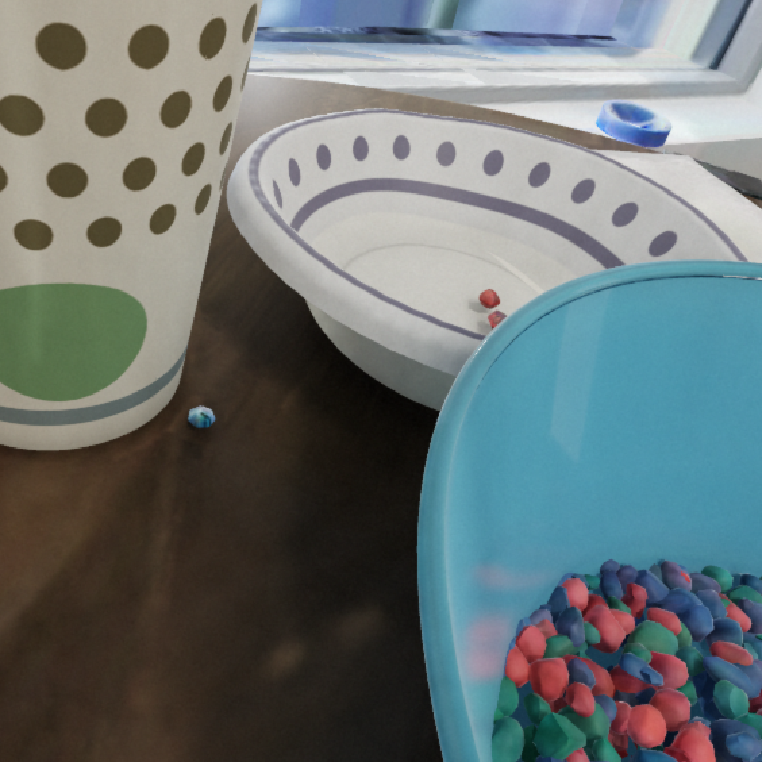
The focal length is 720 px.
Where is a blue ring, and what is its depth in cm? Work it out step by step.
Pixel: (649, 123)
Edges: (599, 113), (669, 133)
Size in pixels = sqrt((669 - 599)^2 + (133 - 113)^2) = 73 px
True size: about 9.4 cm
Distance from the camera = focal length * true size / size in pixels = 720 * 9.4 / 73 = 92.7 cm
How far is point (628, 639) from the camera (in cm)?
13.9
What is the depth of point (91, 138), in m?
0.108
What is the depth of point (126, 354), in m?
0.147
